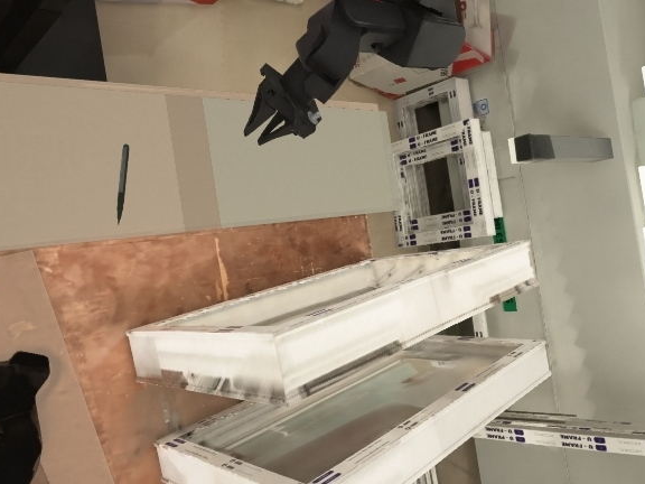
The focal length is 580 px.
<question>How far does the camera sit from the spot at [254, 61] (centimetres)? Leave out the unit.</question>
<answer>226.2</answer>
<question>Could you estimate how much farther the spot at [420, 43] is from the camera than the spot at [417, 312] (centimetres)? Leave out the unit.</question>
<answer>16.6</answer>
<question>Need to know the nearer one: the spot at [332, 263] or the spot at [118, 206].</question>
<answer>spot at [118, 206]</answer>
